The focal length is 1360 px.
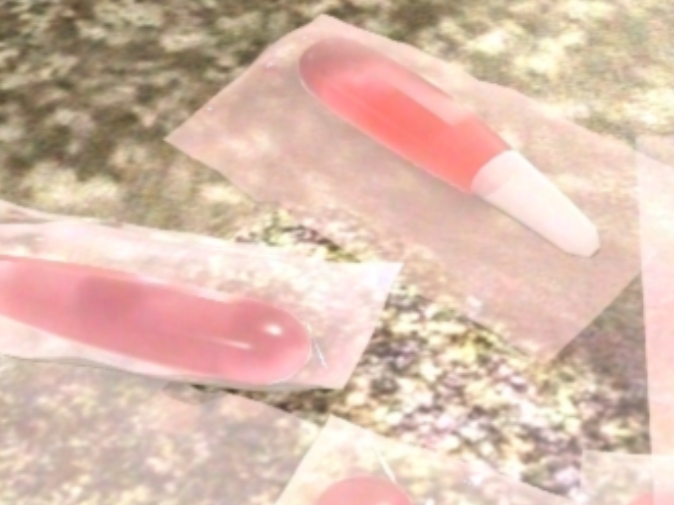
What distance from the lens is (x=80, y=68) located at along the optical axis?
0.369 meters

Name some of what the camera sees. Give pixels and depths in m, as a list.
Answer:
- filled bag [214,328]: 0.240 m

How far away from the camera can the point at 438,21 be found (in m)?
0.382

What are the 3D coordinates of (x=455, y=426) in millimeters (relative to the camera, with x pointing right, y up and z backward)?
(21, -32, -250)

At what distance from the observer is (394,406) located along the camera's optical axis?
25.5 centimetres

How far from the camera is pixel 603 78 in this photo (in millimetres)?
351

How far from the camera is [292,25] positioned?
0.384 m

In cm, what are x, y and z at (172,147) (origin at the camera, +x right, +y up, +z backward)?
(-4.1, 2.6, -33.3)

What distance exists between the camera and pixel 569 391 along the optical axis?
0.843 feet

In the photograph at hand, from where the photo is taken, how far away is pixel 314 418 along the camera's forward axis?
0.253 metres

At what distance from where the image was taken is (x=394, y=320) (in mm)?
275
